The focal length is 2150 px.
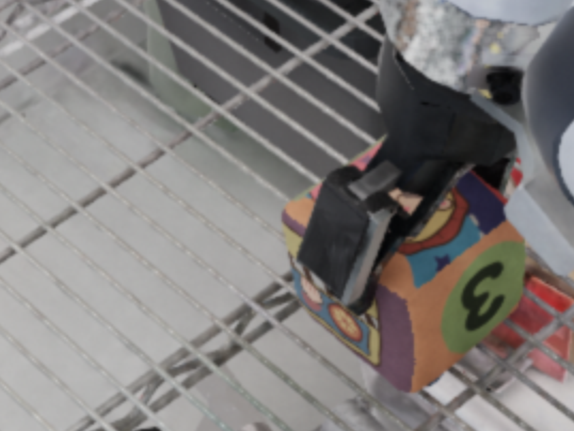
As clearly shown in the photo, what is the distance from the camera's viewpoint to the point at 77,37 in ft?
3.979

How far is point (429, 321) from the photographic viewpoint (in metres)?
0.982

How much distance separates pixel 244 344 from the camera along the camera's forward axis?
1047mm

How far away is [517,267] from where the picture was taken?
1.016 metres

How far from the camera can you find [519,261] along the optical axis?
3.324 feet

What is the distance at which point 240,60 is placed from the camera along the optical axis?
6.691ft

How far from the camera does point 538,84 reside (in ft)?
2.345

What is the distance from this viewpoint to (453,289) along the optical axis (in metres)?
0.983

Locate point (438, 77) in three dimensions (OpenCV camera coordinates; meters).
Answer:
(0.059, -0.054, 0.843)

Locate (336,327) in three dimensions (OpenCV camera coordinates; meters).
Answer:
(0.023, 0.053, 1.031)

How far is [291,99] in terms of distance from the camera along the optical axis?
6.559 feet

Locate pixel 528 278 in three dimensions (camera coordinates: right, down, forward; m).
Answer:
(0.167, 0.044, 1.504)
